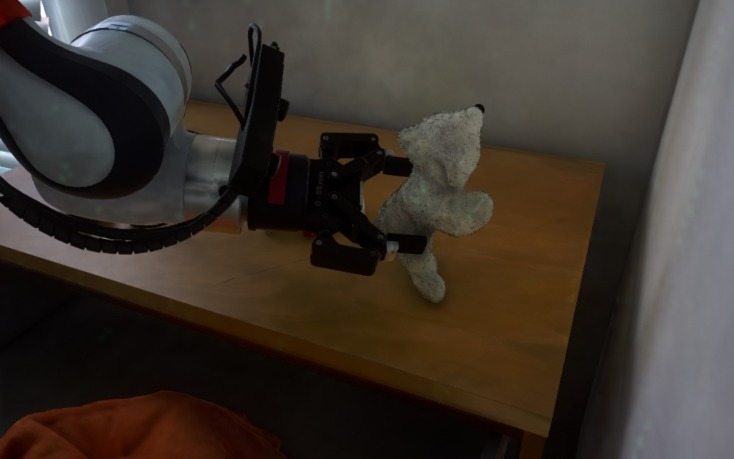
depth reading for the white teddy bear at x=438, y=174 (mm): 489
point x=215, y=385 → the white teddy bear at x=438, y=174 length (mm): 469
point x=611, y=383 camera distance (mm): 693
